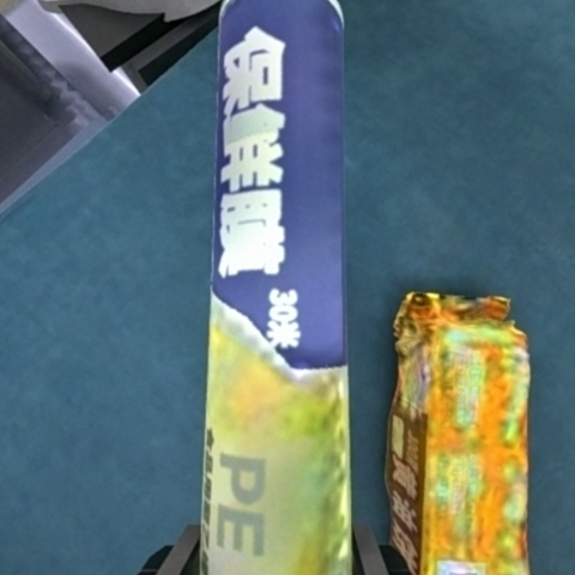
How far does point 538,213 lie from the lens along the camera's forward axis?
0.730 ft

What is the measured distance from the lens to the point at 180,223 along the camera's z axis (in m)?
0.23

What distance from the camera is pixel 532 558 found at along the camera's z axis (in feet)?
0.65

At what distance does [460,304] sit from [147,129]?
0.22 meters

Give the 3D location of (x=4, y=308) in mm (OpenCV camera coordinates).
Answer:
(-172, 12, 234)

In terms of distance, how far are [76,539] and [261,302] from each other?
0.22 metres

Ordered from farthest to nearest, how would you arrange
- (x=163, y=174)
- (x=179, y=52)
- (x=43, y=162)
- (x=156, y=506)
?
(x=43, y=162) > (x=179, y=52) > (x=163, y=174) > (x=156, y=506)

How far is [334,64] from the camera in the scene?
3.90 inches

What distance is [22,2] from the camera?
2.228ft

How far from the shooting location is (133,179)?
0.789 feet

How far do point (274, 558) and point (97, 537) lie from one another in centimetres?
19.0

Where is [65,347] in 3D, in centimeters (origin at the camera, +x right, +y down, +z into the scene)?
(-13.2, 3.6, 22.9)

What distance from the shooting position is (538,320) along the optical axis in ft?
0.70

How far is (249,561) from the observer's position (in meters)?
0.08

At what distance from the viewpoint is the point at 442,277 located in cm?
22.1

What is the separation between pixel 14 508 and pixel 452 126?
34.7 cm

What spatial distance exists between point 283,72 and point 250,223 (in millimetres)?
38

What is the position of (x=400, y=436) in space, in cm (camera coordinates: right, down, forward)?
(6.0, 7.8, 19.2)

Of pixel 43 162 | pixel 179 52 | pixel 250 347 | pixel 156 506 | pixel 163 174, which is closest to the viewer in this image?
pixel 250 347

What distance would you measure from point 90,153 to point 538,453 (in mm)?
326

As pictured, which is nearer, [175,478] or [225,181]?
[225,181]

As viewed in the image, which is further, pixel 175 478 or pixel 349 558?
pixel 175 478

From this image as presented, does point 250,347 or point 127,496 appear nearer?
point 250,347
